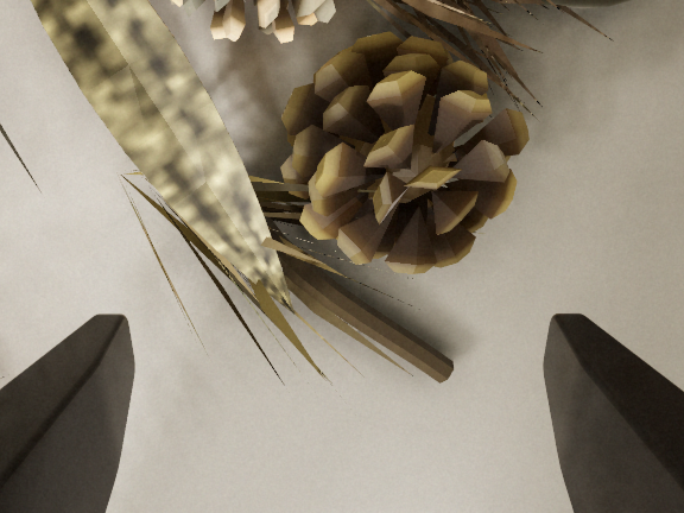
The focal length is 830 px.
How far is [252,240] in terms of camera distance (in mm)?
171

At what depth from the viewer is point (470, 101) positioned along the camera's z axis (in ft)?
0.492

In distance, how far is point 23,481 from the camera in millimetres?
83

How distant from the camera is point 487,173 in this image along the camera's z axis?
0.156 meters

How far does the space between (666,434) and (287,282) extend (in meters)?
0.115

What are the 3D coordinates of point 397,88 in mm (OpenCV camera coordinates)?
(10, -30, 149)

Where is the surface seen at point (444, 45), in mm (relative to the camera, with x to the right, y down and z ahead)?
(22, -44, 174)

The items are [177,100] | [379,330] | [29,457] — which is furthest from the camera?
[379,330]

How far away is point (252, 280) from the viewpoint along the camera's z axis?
0.175 metres

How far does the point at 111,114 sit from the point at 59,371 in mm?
65

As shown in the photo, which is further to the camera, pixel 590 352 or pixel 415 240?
pixel 415 240

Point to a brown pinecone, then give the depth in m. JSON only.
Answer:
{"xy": [399, 145], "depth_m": 0.149}

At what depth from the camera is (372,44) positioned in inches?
6.46

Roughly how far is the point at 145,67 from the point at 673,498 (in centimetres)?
11.3

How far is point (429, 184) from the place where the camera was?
153mm

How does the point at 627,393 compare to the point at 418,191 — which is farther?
the point at 418,191

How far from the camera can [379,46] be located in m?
0.164

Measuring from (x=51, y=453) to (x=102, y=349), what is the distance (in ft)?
0.056
